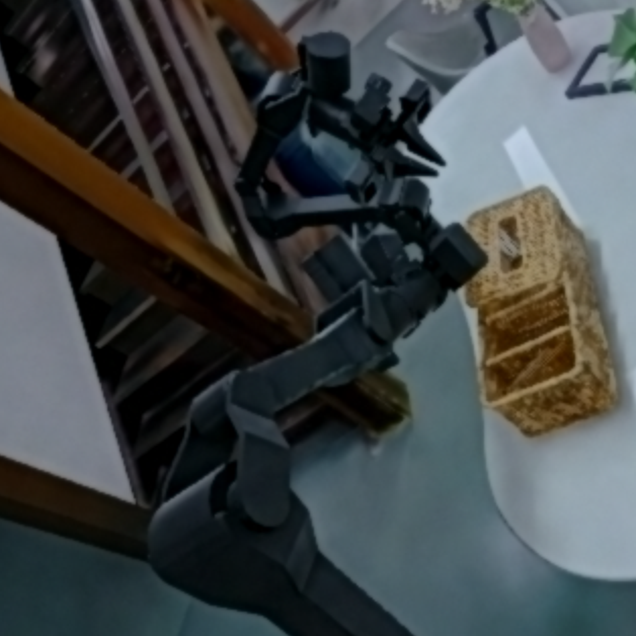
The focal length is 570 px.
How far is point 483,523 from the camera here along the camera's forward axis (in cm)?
150.7

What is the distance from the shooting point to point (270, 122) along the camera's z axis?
0.842 metres

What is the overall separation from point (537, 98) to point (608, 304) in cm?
57.3

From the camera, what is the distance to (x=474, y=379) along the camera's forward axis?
1846mm

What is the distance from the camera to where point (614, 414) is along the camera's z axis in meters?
0.574

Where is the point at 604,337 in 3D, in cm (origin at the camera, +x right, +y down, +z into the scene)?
(35.6, 2.5, 63.1)

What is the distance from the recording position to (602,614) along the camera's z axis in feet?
3.684

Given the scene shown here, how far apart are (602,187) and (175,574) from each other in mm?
752

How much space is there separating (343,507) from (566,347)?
5.105ft

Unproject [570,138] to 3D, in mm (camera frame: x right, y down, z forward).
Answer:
(440, -305, 906)

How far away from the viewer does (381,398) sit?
1903 mm

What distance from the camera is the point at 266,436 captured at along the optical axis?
0.368 m

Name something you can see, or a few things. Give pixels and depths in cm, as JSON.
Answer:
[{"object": "tan wicker box", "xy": [582, 383], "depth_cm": 55.0}]

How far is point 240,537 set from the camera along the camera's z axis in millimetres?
321
